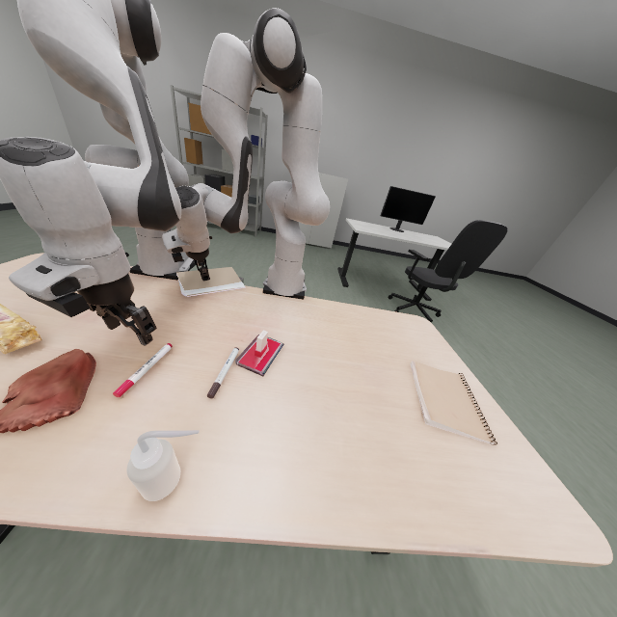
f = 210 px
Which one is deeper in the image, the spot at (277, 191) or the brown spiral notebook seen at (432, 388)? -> spot at (277, 191)
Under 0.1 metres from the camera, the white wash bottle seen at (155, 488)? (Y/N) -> N
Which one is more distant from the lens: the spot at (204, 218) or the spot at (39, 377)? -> spot at (204, 218)
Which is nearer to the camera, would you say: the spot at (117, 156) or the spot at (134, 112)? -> spot at (134, 112)
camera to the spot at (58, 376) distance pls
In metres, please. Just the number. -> 0.407
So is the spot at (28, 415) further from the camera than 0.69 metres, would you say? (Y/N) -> N
